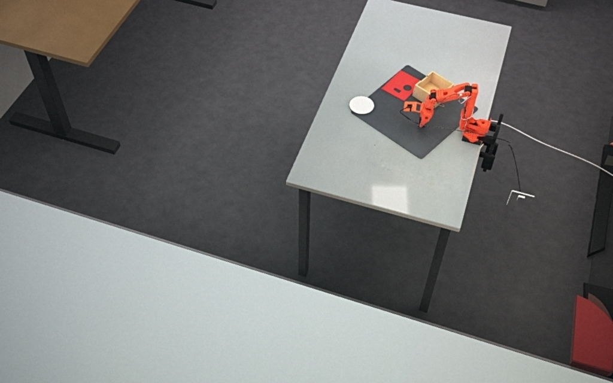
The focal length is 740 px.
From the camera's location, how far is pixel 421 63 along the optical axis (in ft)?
11.04

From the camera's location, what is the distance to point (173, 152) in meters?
4.01

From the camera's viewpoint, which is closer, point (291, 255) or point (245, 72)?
point (291, 255)

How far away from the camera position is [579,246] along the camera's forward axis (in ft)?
12.03

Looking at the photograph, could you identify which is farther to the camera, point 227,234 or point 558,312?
point 227,234

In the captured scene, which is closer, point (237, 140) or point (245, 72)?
point (237, 140)

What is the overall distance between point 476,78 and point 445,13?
459 mm

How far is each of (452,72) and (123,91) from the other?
1964mm

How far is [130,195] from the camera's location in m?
3.82

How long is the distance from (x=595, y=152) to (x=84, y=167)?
9.060ft

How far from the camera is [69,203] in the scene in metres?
3.79

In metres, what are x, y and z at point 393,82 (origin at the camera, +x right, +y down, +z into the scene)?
(0.384, -0.480, 3.275)

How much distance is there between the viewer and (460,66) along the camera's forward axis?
11.003ft

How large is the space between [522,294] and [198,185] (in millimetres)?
1705

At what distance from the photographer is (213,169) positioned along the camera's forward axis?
12.914 ft

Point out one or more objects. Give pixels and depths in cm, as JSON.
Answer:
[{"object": "red flat plate", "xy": [399, 80], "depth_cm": 328.5}]

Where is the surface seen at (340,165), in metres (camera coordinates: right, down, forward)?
(0.139, -0.105, 2.988)

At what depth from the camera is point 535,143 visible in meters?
4.08
